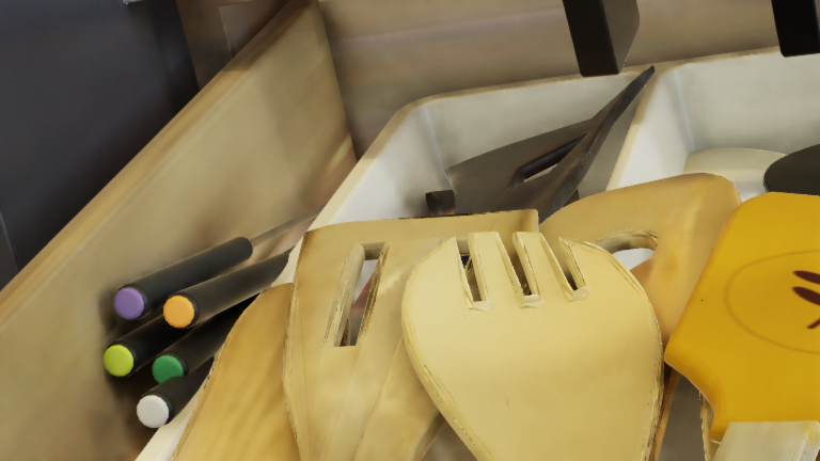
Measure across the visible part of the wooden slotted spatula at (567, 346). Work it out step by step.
Physical size ≈ 6.1 cm
Endpoints: (405, 346), (663, 346)
Size in pixels = 663 - 405 = 258 px
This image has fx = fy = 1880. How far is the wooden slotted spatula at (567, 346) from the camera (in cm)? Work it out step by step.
Distance = focal length * physical size / size in pixels = 1880 * 6.1 / 258 = 44.4 cm
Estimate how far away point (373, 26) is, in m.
0.703
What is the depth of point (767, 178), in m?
0.601
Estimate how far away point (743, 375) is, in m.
0.413
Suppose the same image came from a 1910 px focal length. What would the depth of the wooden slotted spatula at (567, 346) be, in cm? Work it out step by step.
Distance = focal length * physical size / size in pixels = 1910 * 6.1 / 258 = 45.2 cm
